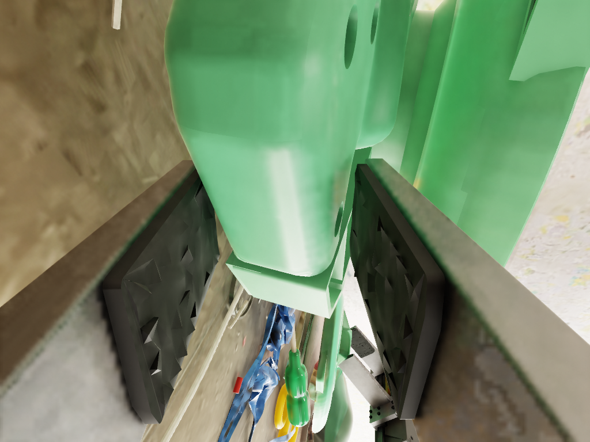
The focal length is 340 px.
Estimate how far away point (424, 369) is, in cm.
4.1
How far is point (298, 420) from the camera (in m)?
0.318
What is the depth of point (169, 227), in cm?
5.0
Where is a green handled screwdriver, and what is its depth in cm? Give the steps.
Position in the image: (294, 367)
Endpoints: (284, 376), (306, 374)
Apparent size = √((306 - 284)² + (376 - 374)²) = 22 px
True size ≈ 2.0 cm
Depth = focal length × true size / apparent size = 340 × 2.0 / 22 = 30.9 cm
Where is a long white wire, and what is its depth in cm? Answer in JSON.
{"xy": [181, 410], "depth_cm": 13.3}
